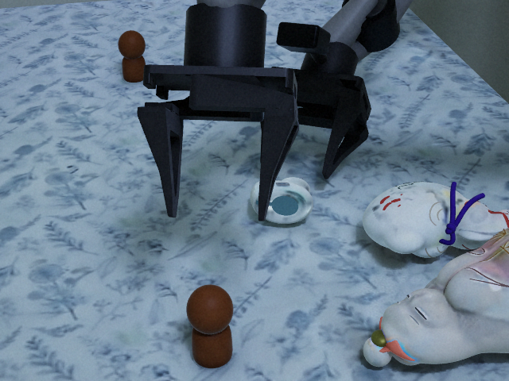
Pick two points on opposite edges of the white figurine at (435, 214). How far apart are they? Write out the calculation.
Real span ≈ 6.9 cm
Edge pixels: (435, 183), (435, 256)
Apparent span = 256 − 183 = 73 px
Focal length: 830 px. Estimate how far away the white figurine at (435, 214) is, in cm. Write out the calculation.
Depth = focal length × real span / apparent span = 830 × 6.9 / 73 = 78.5 cm
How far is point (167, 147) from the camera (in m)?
0.562
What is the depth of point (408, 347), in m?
0.609
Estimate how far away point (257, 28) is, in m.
0.571
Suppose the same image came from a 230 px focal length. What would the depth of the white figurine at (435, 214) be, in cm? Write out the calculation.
Depth = focal length × real span / apparent span = 230 × 6.9 / 73 = 21.7 cm
